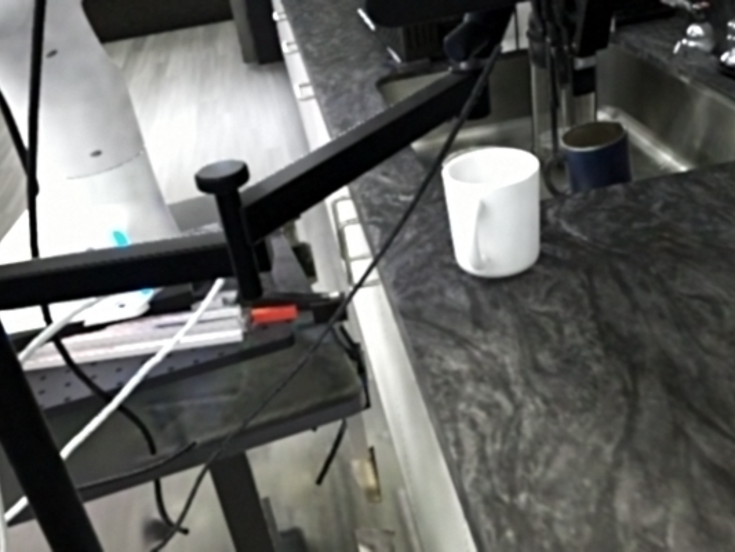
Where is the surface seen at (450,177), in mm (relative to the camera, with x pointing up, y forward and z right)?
(86, 709, 72)

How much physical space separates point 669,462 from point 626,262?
243 millimetres

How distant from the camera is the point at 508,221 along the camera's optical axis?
2.209 ft

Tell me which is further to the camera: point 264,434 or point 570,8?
point 264,434

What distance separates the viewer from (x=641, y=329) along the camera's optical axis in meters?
0.61

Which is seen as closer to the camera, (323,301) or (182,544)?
(323,301)

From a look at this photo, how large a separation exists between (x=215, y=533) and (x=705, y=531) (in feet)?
4.24

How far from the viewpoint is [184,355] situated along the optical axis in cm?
82.1

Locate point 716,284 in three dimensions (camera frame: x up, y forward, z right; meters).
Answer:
(-0.007, 0.647, 0.279)

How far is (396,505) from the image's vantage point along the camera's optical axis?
157.8 centimetres

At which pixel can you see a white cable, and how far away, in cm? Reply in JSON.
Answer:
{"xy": [215, 289], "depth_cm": 66.6}

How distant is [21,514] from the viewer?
0.69 metres

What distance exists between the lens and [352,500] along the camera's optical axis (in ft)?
5.28

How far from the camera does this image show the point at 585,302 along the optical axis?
2.142 feet

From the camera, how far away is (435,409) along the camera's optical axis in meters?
0.57

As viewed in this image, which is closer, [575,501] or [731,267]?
[575,501]

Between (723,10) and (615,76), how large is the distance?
7.24 inches

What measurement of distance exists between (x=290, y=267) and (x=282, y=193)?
1.875 ft

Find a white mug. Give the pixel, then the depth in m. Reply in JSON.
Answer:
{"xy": [491, 228], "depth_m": 0.676}
